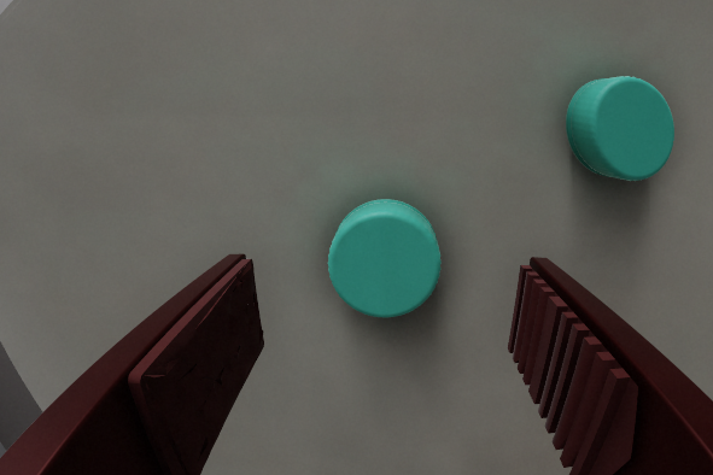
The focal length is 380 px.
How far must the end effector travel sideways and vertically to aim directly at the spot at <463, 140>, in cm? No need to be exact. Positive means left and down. (-2, -3)
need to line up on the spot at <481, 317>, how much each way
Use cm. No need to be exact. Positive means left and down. (-3, 3)
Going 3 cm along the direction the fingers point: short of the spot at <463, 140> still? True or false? true
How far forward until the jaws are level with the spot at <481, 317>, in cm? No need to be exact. 4
